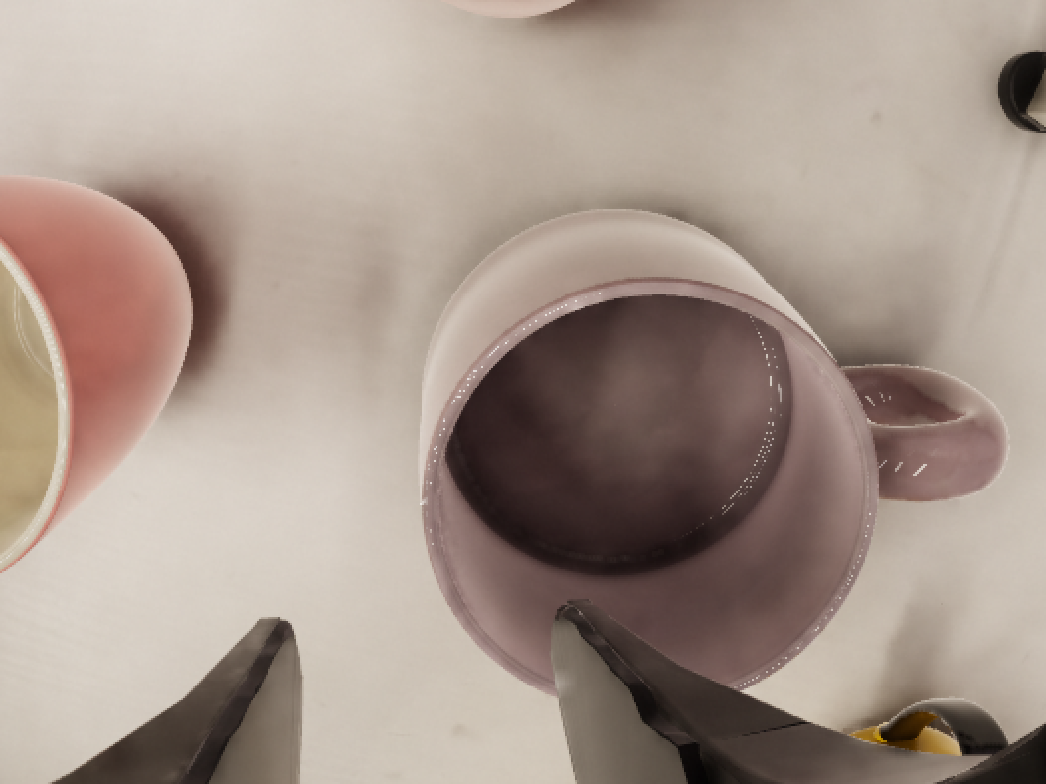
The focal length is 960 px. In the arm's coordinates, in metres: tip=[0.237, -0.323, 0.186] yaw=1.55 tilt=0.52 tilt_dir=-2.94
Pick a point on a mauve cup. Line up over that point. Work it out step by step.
Mauve cup: at (567, 416)
Spot straight below the gripper: (463, 390)
Gap right in the picture: about 0.027 m
Gap up in the picture: about -0.007 m
Picture right, in the arm's axes = (cos(yaw), sin(yaw)) = (cos(1.55), sin(1.55)) = (0.021, 1.000)
Picture up, in the arm's axes = (-sin(yaw), cos(yaw)) = (-1.000, 0.021)
Move = gap right * picture right + gap up * picture up = 0.027 * (0.021, 1.000) + (-0.007) * (-1.000, 0.021) = (0.008, 0.027) m
New position = tip + move = (0.237, -0.323) + (0.008, 0.027) = (0.245, -0.296) m
Distance to move = sqrt(0.008^2 + 0.027^2) = 0.028 m
Already lined up (within 0.02 m)? 0.028 >= 0.02, so no
